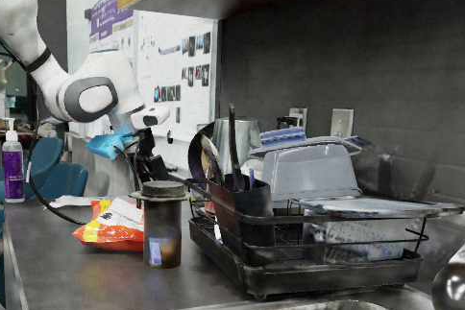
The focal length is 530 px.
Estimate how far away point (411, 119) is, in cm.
89.1
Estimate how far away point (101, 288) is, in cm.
77.0
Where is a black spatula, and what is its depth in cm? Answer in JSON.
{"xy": [236, 173], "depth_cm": 69.4}
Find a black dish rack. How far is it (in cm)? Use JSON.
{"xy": [402, 270], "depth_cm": 78.4}
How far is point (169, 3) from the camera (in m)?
1.318
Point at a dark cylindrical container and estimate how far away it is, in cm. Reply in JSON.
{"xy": [162, 220], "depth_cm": 85.2}
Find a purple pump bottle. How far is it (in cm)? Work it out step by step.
Pixel: (9, 165)
Edge pixels: (10, 118), (15, 202)
Size in pixels = √((15 − 10)² + (202 − 118)²) = 84 px
True size ≈ 21.2 cm
Distance from the camera = focal length × true size ÷ size in pixels = 530 × 21.2 ÷ 84 = 133.8 cm
